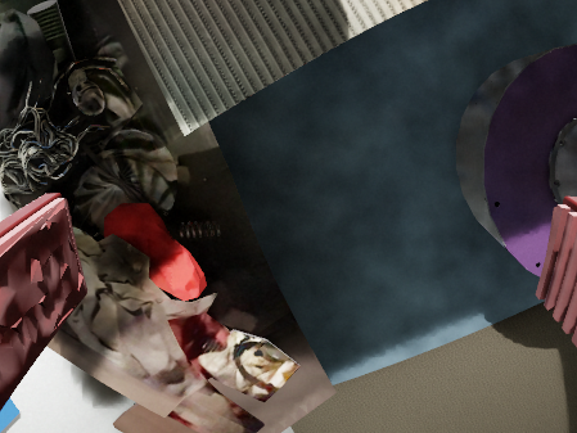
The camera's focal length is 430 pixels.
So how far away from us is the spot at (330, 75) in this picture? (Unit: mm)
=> 1109 mm
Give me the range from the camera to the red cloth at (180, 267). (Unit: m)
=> 0.629 m
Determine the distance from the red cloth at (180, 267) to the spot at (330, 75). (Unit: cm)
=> 72.0 cm
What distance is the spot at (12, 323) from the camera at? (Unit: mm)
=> 55 mm
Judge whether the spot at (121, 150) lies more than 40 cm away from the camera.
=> yep
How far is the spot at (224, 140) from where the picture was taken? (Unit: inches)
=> 47.2 in
